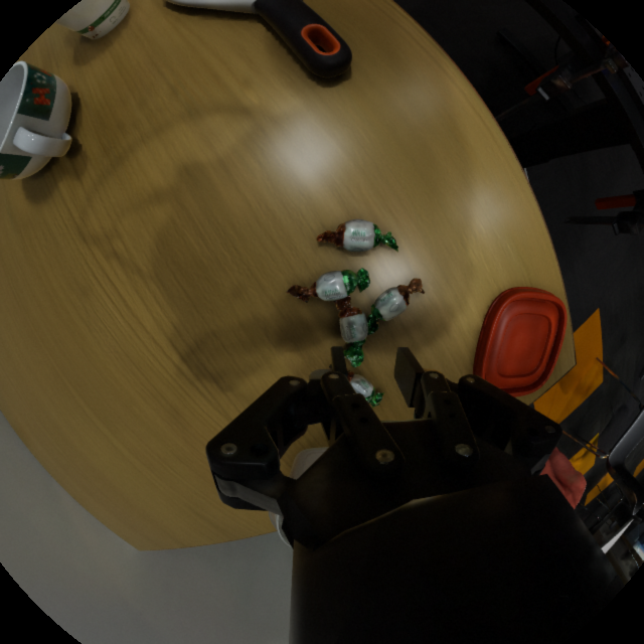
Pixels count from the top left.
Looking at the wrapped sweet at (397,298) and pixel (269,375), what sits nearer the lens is the wrapped sweet at (397,298).
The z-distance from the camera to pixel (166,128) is 16.6 cm.
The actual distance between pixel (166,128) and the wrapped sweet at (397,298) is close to 23.7 cm.
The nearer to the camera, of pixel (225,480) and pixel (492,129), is pixel (225,480).
